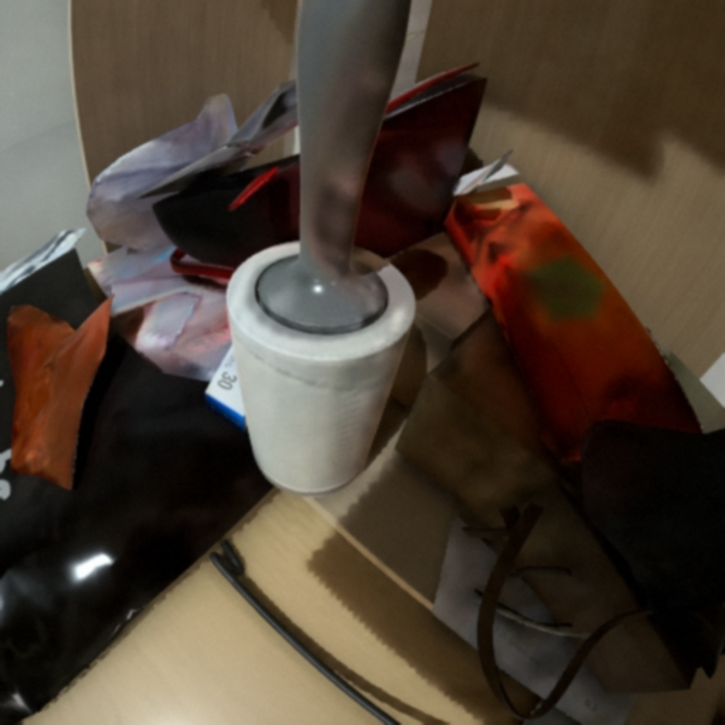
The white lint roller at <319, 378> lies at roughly 4.3 inches from the camera.
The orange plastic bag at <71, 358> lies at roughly 7.3 inches from the camera.
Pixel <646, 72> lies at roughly 4.9 inches from the camera.
